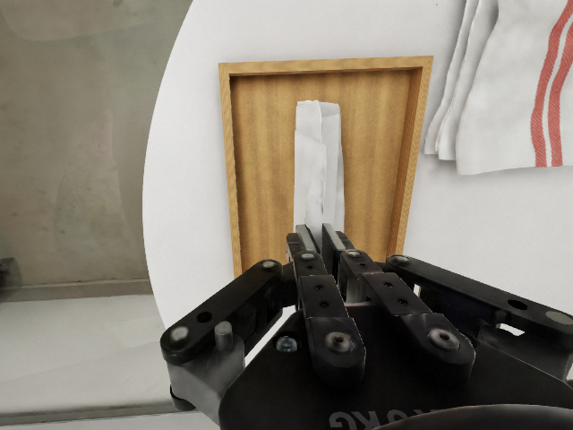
Distance and direction, both horizontal and vertical, from the gripper's aim to the wooden tray wall at (348, 62)?
1) 4.6 centimeters left / 11.3 centimeters up
2) 4.6 centimeters left / 11.3 centimeters down
3) 4.6 centimeters right / 11.3 centimeters down
4) 4.6 centimeters right / 11.3 centimeters up
4)
